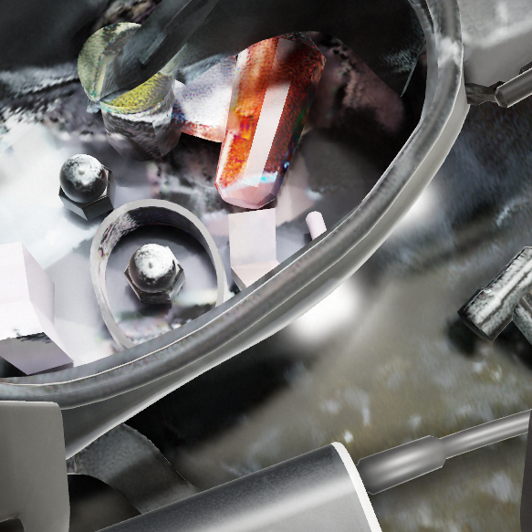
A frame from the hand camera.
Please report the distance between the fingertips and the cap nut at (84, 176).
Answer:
22 cm
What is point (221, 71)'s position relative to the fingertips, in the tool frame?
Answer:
left: 2 cm, up: 5 cm, forward: 22 cm
